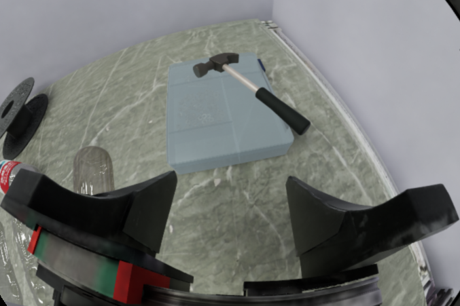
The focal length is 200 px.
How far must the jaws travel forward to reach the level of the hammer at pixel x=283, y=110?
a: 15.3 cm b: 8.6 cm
b
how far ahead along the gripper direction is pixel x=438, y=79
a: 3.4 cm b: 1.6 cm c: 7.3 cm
c
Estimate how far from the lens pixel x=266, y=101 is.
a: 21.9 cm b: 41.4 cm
a
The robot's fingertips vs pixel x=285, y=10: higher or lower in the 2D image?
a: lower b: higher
a
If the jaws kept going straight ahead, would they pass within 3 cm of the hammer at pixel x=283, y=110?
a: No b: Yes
a
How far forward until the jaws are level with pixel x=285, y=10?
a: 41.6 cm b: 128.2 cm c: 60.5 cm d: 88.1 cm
a
